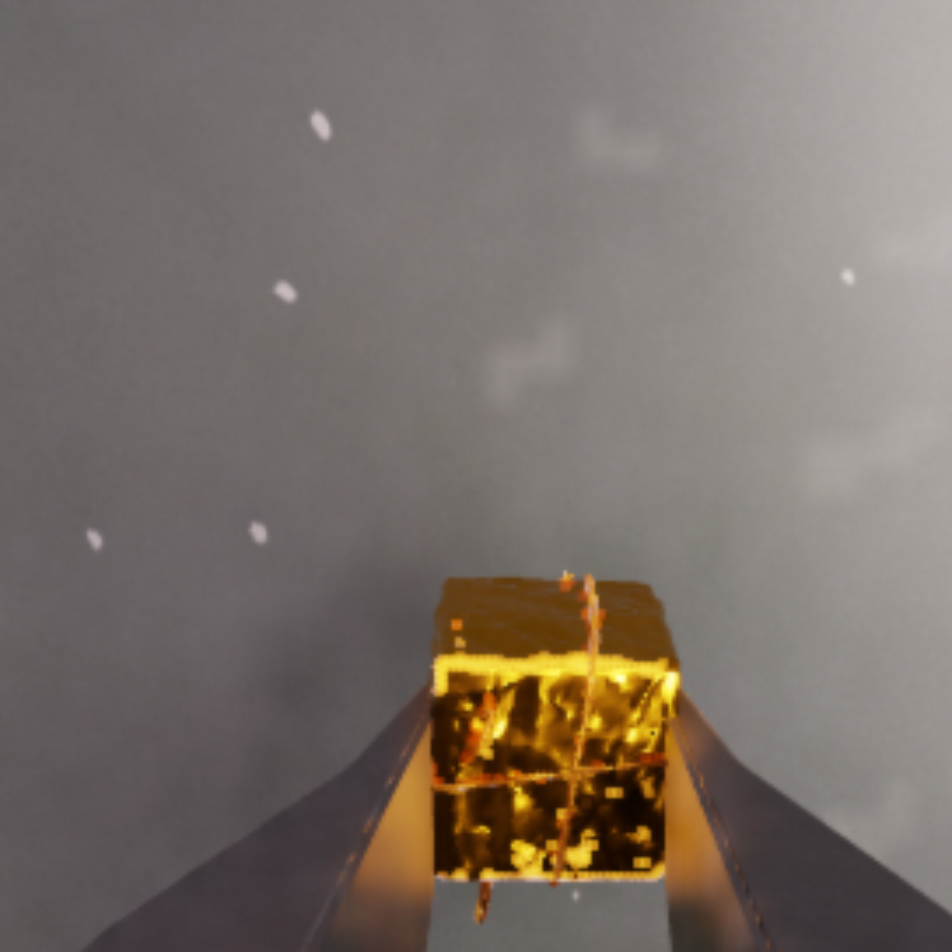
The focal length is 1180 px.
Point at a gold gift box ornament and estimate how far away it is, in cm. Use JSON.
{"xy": [579, 733], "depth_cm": 15.1}
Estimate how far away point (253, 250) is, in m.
0.223
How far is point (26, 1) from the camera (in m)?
0.216
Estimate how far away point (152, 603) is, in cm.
23.7
